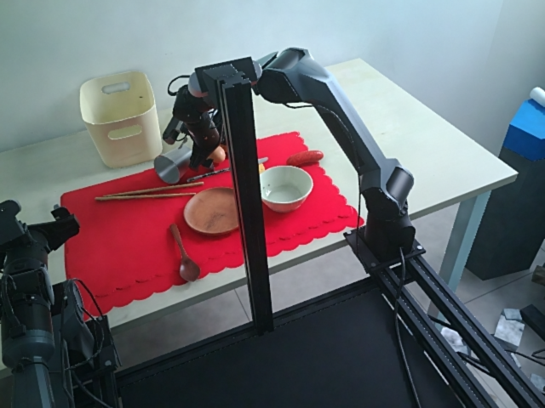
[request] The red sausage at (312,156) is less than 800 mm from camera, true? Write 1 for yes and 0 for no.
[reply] 0
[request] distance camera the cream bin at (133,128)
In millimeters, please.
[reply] 1319
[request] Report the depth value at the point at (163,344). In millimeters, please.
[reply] 1654
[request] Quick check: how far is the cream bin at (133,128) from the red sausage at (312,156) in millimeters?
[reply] 534
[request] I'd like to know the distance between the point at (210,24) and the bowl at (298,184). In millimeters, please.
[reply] 562
